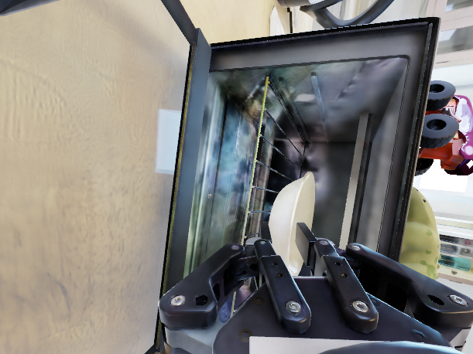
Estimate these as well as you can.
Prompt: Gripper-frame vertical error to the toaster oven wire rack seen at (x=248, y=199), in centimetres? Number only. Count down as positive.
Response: -2.8

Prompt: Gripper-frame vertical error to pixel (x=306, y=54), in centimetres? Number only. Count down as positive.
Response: -14.9

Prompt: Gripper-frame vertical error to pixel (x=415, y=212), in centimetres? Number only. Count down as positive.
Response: -0.8

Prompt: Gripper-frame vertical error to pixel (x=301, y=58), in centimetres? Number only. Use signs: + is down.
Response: -14.6

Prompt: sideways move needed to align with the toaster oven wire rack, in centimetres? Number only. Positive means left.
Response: +3.0

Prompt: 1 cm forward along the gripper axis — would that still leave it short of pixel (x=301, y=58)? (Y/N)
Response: Y

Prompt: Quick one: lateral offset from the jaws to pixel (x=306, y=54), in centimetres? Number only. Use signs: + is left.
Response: -1.9

